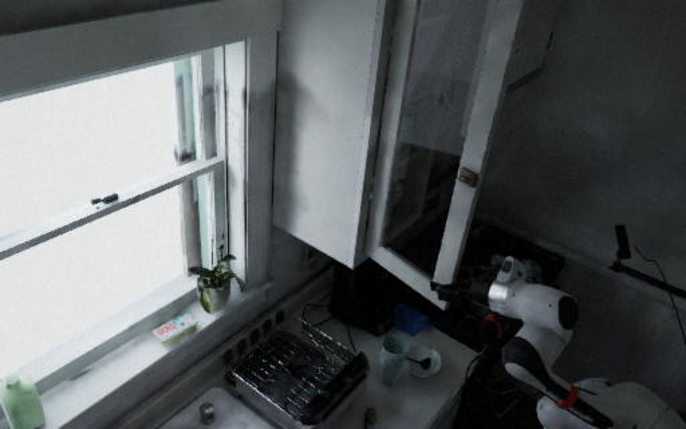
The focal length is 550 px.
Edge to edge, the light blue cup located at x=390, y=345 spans nine centimetres.
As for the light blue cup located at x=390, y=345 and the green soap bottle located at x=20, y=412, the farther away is the light blue cup.
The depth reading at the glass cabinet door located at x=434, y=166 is one hundred thirty-two centimetres.
